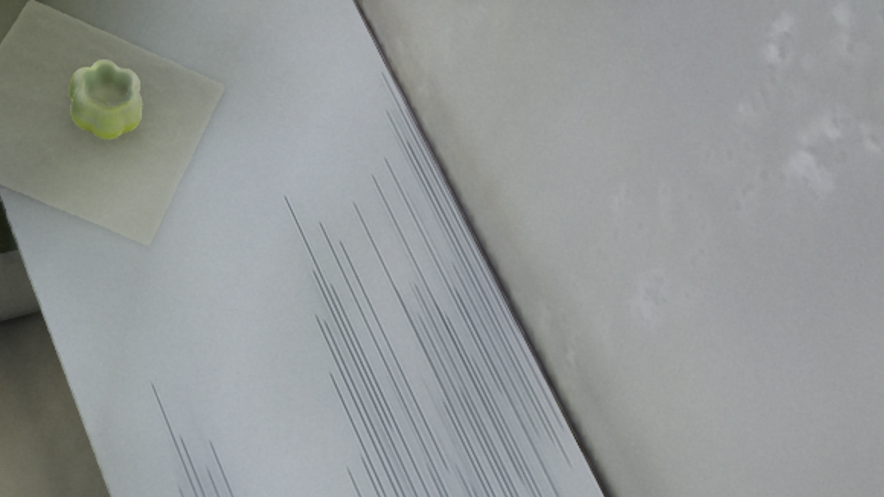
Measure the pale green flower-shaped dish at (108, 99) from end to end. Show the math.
True span ≈ 5.7 cm
Edge pixels: (105, 59), (105, 138)
Span in the image = 138 − 59 = 79 px
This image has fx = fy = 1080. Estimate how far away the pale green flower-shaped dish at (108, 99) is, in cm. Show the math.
Distance = focal length × true span / span in the image = 1080 × 5.7 / 79 = 77.9 cm
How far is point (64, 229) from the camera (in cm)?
75.7
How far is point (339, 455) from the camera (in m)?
0.752
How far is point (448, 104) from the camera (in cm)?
88.2
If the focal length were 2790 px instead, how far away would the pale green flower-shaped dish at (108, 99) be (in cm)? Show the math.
Distance = focal length × true span / span in the image = 2790 × 5.7 / 79 = 201.3 cm
